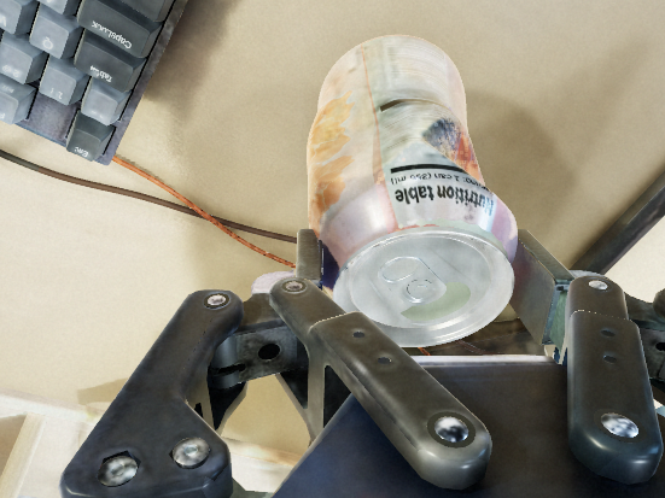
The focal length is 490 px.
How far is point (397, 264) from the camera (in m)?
0.143
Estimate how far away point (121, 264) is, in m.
0.363
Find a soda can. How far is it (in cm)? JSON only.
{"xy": [395, 146], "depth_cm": 14.5}
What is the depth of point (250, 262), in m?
0.366
